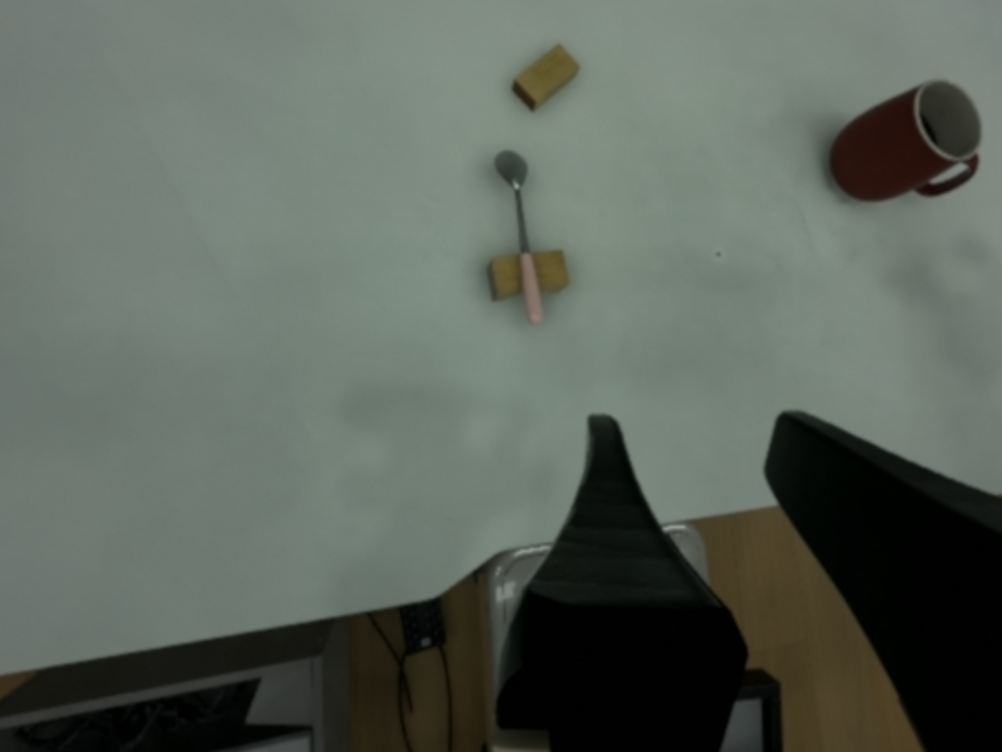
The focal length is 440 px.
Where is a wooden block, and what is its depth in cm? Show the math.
Pixel: (562, 71)
Edge pixels: (520, 98), (571, 55)
Size in the image = √((571 - 520)² + (98 - 55)²) = 67 px
True size ≈ 6.1 cm
Depth = focal length · true size / size in the image = 440 · 6.1 / 67 = 40.1 cm
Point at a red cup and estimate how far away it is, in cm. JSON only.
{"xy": [936, 117], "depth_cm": 41.5}
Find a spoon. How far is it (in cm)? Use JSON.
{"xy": [517, 171], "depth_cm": 33.7}
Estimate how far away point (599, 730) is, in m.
0.047
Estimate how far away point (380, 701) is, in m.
0.978
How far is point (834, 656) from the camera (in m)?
1.249
